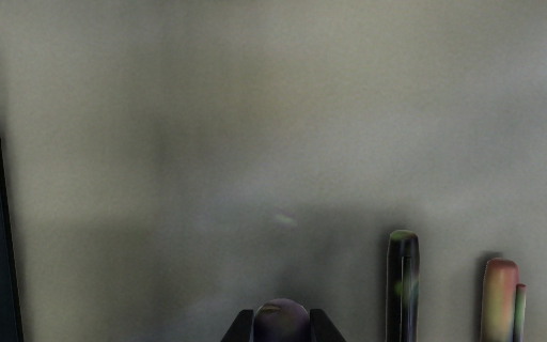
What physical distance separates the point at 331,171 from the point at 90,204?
2.67 inches

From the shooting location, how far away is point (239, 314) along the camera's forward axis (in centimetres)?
9.9

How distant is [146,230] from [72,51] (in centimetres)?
5.2

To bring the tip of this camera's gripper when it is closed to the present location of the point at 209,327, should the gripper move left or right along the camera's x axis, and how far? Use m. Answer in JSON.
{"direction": "left", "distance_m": 0.021}

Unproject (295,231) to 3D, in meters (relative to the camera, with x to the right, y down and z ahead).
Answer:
(0.006, 0.017, 0.119)

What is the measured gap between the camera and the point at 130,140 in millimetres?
116

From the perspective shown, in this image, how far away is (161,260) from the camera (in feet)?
0.397

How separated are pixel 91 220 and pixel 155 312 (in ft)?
0.106

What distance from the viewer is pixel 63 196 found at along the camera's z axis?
0.118 m

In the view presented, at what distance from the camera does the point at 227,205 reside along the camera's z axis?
0.118 metres

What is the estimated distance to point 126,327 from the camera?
0.125 metres

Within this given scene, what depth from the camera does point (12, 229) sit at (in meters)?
0.120

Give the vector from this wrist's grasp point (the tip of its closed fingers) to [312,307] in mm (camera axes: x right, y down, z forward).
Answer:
(9, 0, 17)

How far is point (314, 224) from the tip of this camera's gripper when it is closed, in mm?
29

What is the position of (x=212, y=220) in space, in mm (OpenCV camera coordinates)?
(-17, 14, 119)

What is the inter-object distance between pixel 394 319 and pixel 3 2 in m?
0.132

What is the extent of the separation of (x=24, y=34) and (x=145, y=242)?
0.064 meters

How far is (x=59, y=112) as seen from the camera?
11.5 centimetres

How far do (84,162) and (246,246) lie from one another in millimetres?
50

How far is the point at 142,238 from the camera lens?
0.120 m

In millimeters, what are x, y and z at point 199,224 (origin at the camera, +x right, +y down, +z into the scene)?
(-21, 15, 119)
